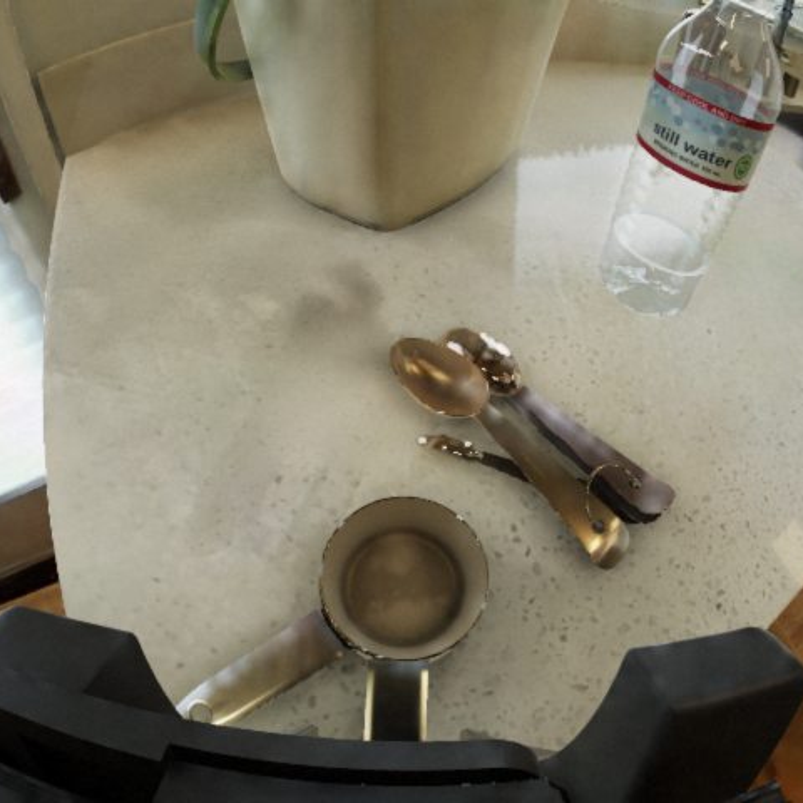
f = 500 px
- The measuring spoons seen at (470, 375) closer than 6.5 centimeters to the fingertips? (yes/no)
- no
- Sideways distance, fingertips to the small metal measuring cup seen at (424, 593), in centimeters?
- 1.2 centimeters to the right
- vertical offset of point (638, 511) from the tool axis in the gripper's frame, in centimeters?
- 4.2 centimeters up
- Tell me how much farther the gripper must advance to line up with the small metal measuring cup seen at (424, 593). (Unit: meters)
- 0.053 meters
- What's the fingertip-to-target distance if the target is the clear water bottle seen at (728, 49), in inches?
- 11.3 inches
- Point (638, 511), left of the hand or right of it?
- right
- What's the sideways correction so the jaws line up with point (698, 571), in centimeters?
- 13.5 centimeters to the right
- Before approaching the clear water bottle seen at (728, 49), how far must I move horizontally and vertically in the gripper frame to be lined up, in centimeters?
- 14.0 centimeters to the right; 24.2 centimeters up
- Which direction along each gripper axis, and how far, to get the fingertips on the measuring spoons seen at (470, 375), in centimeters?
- 3.6 centimeters to the right; 9.3 centimeters up; 12.2 centimeters forward
